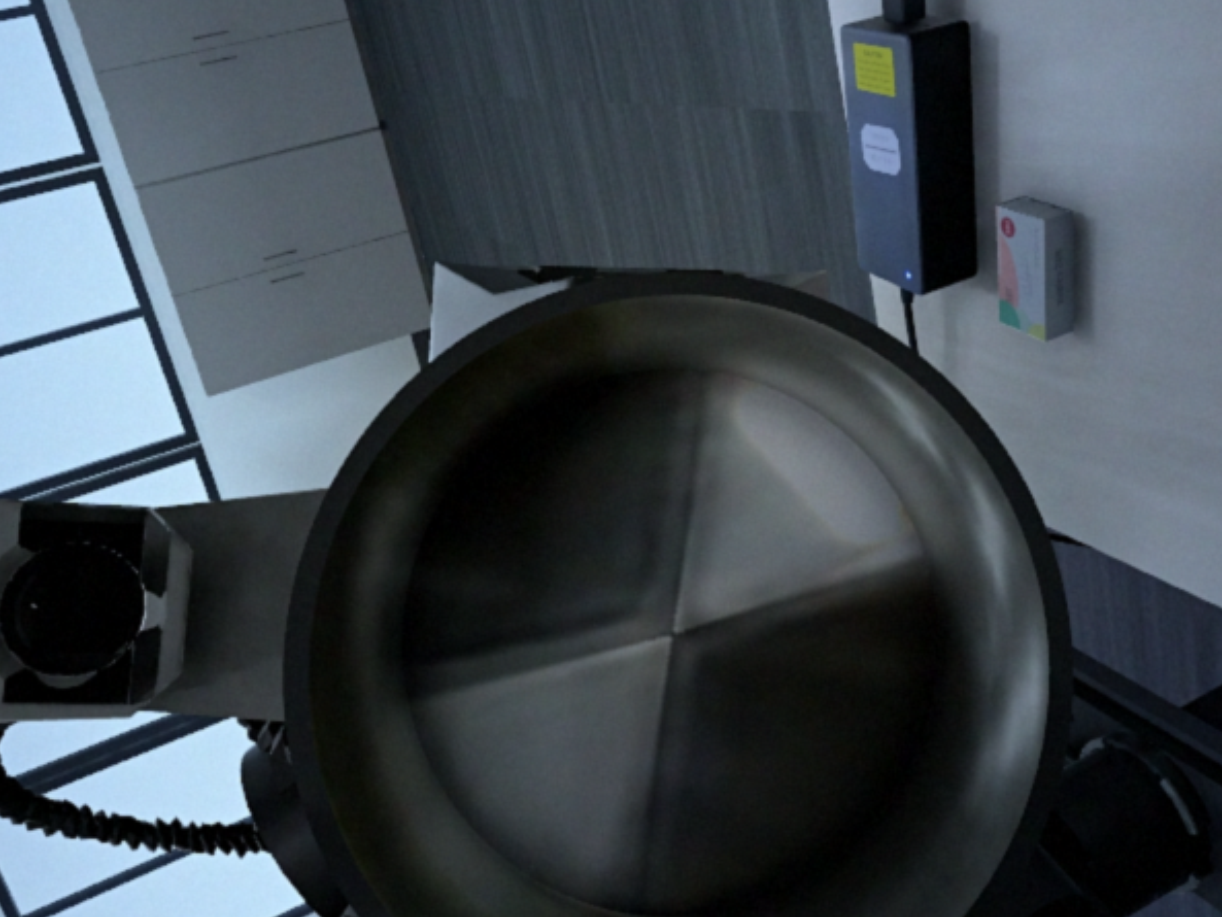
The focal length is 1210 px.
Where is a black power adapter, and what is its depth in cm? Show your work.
Position in the image: (922, 163)
Opposite edges: (847, 115), (972, 110)
Size in the image = sqrt((972 - 847)**2 + (115 - 110)**2) = 125 px
True size ~ 5.9 cm
Distance from the camera = focal length * true size / size in the image = 1210 * 5.9 / 125 = 57.1 cm
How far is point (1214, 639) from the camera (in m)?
1.583
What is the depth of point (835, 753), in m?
0.132
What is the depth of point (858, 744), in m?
0.132
